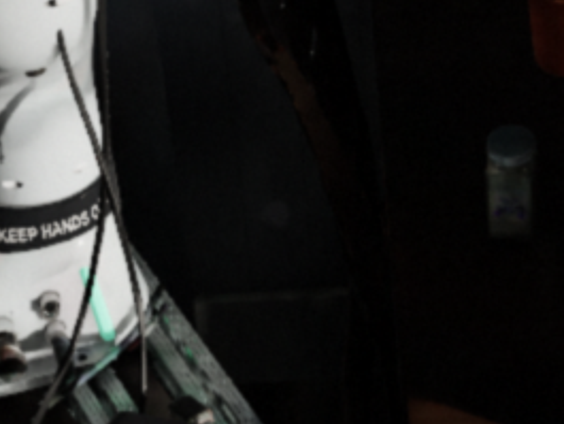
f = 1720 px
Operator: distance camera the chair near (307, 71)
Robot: It's roughly 172 centimetres from the lens.
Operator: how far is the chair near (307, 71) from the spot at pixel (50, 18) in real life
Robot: About 61 centimetres apart.
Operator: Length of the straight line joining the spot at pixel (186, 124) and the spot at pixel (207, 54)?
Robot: About 11 centimetres, straight-line.
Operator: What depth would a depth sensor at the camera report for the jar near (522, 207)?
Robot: Around 151 centimetres.
